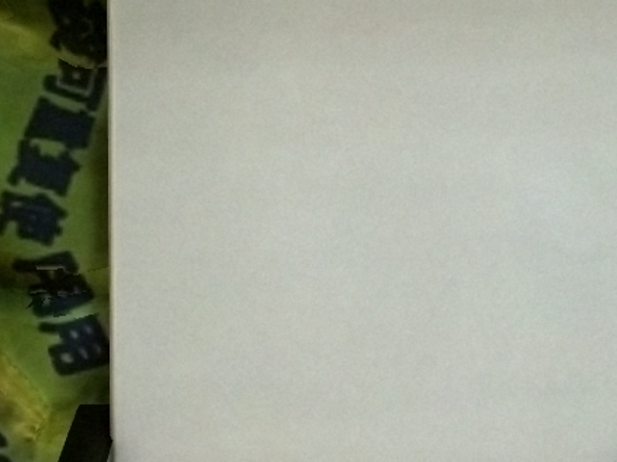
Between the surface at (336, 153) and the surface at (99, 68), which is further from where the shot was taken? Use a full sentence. Of the surface at (99, 68) and the surface at (336, 153), the one with the larger depth is the surface at (99, 68).
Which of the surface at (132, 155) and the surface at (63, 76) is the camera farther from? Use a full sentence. Seen from the camera, of the surface at (132, 155) and the surface at (63, 76) the further one is the surface at (63, 76).
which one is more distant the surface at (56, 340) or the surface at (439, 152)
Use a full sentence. When the surface at (56, 340) and the surface at (439, 152) are compared by camera distance, the farther is the surface at (56, 340).
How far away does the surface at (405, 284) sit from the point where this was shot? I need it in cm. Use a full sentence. The distance between the camera and the surface at (405, 284) comes out to 17.1 cm.
